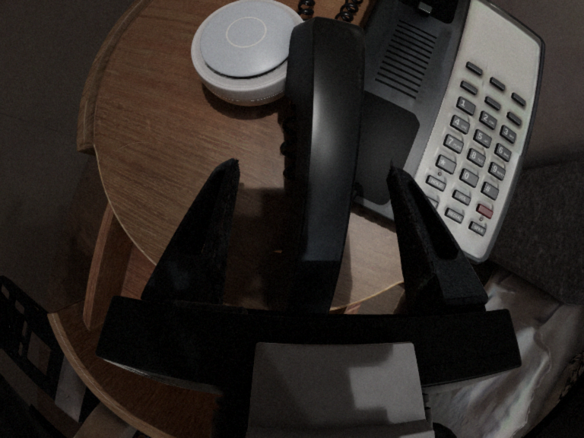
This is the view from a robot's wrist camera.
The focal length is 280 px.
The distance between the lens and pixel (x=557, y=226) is 316mm.
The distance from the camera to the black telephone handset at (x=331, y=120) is 133mm.
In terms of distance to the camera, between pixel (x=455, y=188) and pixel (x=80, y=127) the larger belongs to pixel (x=80, y=127).
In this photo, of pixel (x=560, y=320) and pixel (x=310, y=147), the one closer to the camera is pixel (x=310, y=147).
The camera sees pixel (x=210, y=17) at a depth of 151mm.
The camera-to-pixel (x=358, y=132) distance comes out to 137mm.
